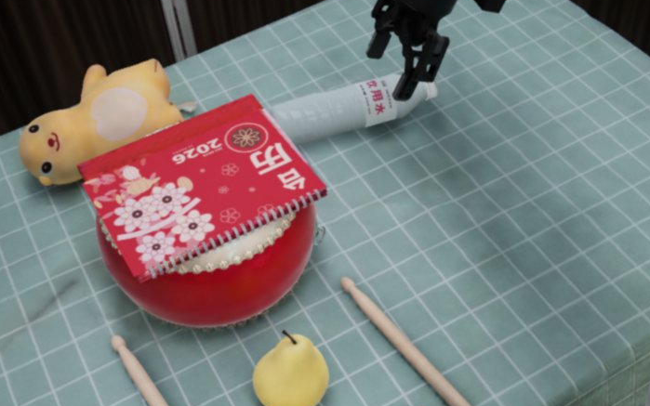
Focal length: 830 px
In this image, the spot at pixel (629, 97) is behind the pear located at (290, 386) by roughly 32.7 centimeters.
Between the spot at pixel (555, 386) and the spot at pixel (555, 41), the lens is nearest to the spot at pixel (555, 386).
The scene depth at the spot at pixel (303, 181) is 86.3 centimeters.
The red spiral calendar located at (260, 173) has a depth from the camera of 87.2 centimeters.
